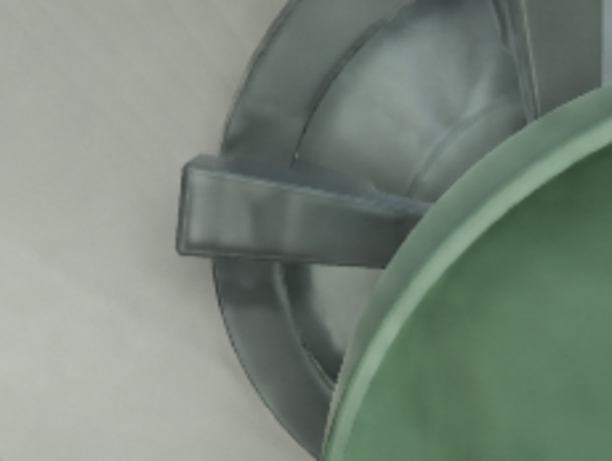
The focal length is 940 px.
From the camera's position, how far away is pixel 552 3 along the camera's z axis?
0.153 metres

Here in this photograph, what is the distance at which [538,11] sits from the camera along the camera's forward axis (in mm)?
153

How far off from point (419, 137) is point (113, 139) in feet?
0.191

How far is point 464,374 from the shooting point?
0.525 feet

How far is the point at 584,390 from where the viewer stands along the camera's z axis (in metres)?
0.161

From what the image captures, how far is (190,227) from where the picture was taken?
164mm

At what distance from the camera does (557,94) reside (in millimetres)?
157

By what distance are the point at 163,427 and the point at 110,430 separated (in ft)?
0.038

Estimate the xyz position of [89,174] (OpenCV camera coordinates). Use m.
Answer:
(-0.042, -0.011, 0.184)

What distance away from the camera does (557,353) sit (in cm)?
15.9

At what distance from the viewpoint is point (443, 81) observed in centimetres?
17.1

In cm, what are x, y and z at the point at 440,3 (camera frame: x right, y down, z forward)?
(2.4, -4.0, 17.3)

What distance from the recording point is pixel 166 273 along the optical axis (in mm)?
190

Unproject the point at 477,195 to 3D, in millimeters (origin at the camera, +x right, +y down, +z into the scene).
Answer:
(20, -4, 109)

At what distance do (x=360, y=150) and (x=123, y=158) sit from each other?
0.046m
